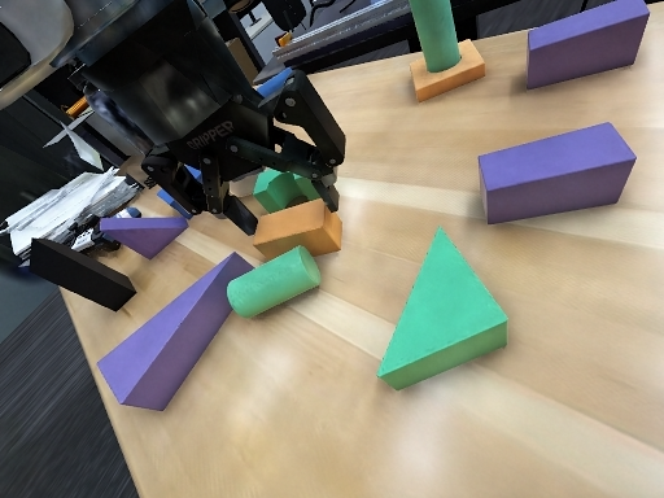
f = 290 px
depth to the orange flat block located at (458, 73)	323 millimetres
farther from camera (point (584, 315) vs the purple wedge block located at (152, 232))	the purple wedge block located at (152, 232)
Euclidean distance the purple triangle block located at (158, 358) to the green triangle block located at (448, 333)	231 millimetres
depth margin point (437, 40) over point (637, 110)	98 millimetres
